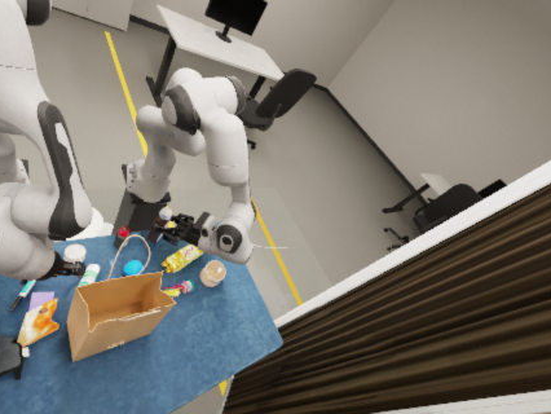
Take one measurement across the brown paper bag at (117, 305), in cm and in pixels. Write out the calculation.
Real size ≈ 30.0 cm
Edge pixels: (71, 349), (151, 273)
Size in pixels = √((151 − 71)² + (349 − 273)²) = 110 px
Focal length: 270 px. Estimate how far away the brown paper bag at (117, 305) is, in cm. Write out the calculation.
Depth = focal length × real size / size in pixels = 270 × 30.0 / 110 = 73.6 cm
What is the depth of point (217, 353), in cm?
94.2
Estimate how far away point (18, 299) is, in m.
0.750
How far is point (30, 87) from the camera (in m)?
0.455
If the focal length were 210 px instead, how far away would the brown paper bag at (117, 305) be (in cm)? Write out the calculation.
Depth = focal length × real size / size in pixels = 210 × 30.0 / 110 = 57.3 cm
